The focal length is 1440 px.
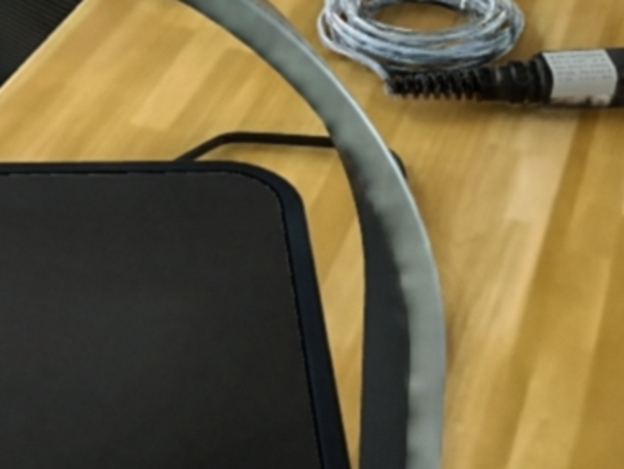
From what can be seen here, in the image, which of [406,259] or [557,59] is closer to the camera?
[406,259]

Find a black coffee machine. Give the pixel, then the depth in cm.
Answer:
[166, 418], 26.2 cm

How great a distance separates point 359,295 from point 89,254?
1.612ft

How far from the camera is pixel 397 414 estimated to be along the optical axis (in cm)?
18.8

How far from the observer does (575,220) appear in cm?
85.3

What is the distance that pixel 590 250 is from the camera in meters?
0.831

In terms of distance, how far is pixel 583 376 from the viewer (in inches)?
29.32

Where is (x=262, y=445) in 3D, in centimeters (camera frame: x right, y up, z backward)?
(-0.9, -3.7, -25.9)

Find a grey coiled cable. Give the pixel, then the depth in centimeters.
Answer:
[410,45], 97.5 centimeters

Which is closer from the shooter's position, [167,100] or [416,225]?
[416,225]

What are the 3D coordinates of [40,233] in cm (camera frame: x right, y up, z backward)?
(-5.8, 0.0, -30.3)

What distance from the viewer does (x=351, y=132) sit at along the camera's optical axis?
169 millimetres

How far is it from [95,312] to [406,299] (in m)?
0.121

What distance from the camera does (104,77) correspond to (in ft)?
3.114

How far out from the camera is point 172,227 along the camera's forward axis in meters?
0.308

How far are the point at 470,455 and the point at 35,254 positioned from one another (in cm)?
43.0

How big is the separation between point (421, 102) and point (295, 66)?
78.8cm

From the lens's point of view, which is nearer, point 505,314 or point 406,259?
point 406,259

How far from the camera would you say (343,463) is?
257 mm
